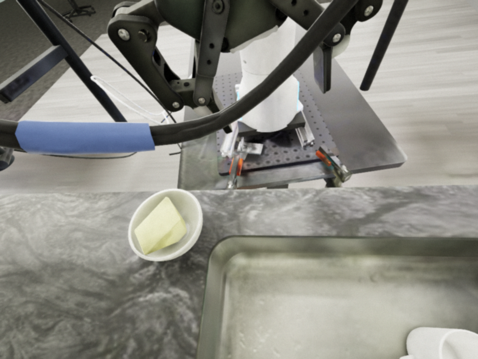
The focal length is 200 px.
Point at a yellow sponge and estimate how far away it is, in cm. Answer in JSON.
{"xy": [150, 234], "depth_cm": 29.2}
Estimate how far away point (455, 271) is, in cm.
38.1
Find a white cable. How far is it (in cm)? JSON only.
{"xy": [104, 89], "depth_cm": 40.5}
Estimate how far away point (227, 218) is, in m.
0.35
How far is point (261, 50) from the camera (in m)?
0.37
